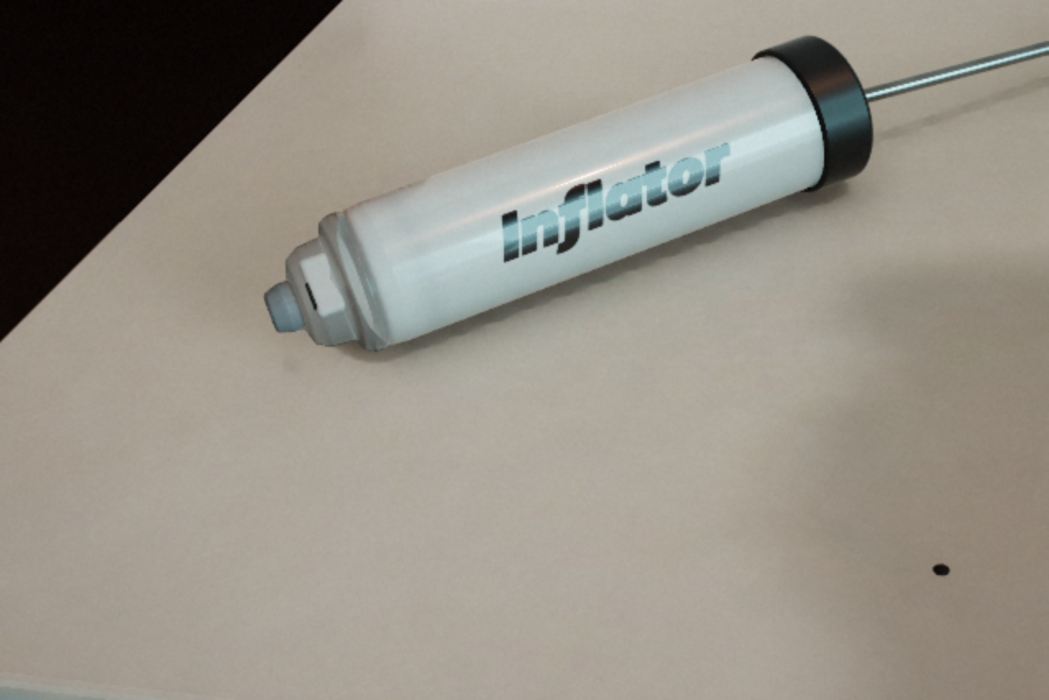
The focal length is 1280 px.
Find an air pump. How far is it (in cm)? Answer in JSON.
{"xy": [430, 224], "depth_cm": 29.1}
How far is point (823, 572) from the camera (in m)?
0.216
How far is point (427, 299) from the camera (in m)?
0.291
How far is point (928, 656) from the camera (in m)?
0.196
